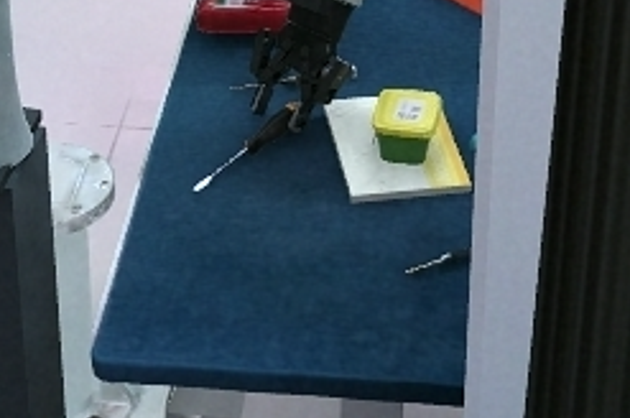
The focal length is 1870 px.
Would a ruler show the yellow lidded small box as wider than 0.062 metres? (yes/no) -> Yes
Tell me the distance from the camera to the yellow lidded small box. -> 2.26 metres
